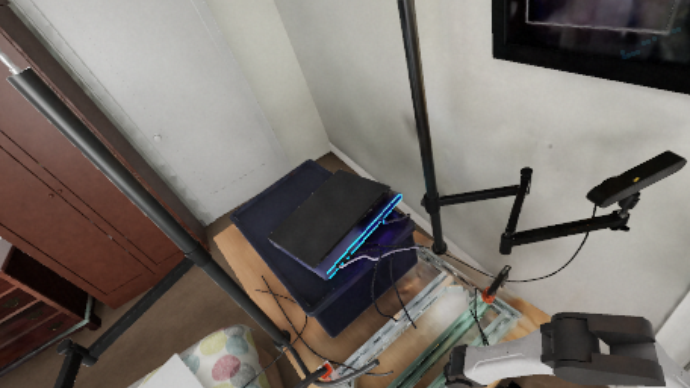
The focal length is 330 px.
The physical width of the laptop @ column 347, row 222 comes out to 36.4cm.
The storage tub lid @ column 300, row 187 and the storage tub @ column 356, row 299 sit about 50.2cm from each other.
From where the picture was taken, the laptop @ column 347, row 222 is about 98.2cm away.
